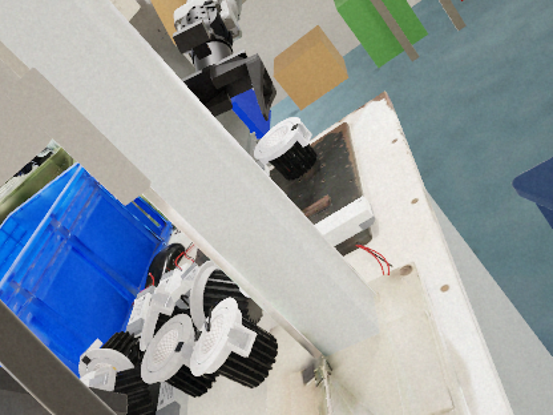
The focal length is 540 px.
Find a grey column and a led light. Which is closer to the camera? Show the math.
Grey column: at (156, 109), depth ~ 39.5 cm
Led light: at (235, 354), depth ~ 55.1 cm
Comparison: 39.5 < 55.1
Closer: grey column
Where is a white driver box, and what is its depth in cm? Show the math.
Pixel: (358, 221)
Edge pixels: (339, 210), (354, 235)
Size in the image = sqrt((354 - 339)**2 + (235 - 210)**2) = 29 px
True size ~ 3.5 cm
Depth = focal length * true size / size in the image = 540 * 3.5 / 29 = 65.2 cm
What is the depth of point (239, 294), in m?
0.627
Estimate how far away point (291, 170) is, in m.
0.821
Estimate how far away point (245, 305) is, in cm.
62.2
